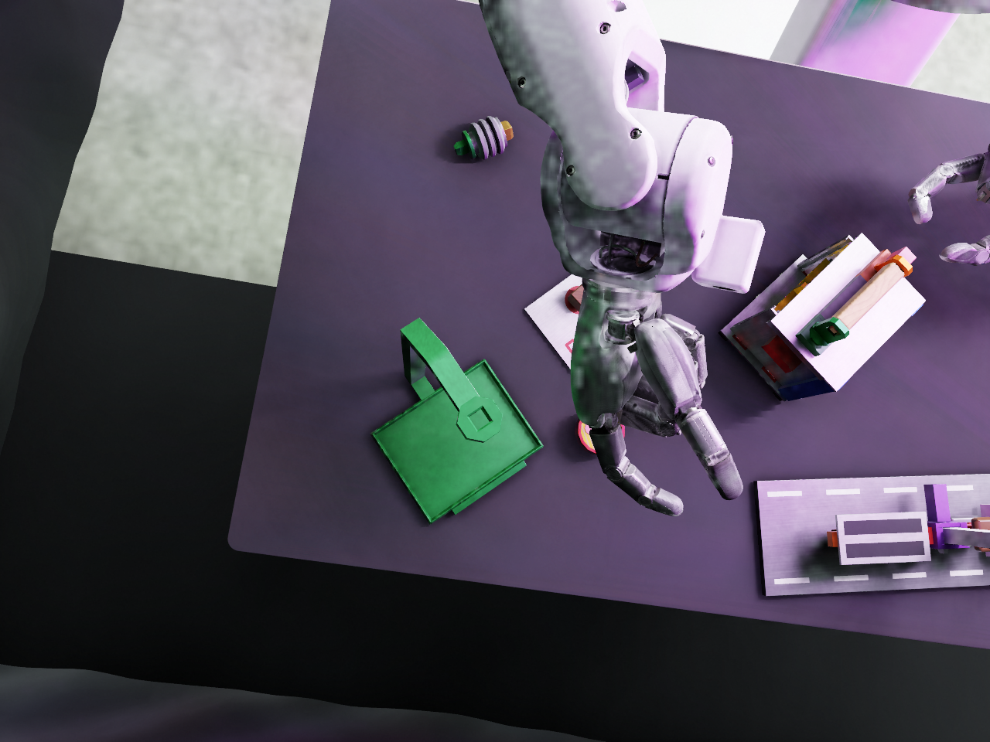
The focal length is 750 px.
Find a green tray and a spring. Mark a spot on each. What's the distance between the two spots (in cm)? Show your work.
Green tray: pixel (456, 457), depth ≈ 73.3 cm
Spring: pixel (490, 135), depth ≈ 74.8 cm
Offset in the image plane ≈ 32.0 cm
Depth offset = 74.8 − 73.3 = 1.5 cm
Distance = √(offset in the image plane² + depth offset²) = √(32.0² + 1.5²) = 32.0 cm
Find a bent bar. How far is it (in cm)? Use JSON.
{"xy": [963, 535], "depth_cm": 68.7}
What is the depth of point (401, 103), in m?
0.784
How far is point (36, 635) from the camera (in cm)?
136.4
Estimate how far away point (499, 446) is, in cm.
73.9
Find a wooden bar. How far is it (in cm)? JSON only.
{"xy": [877, 284], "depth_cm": 64.7}
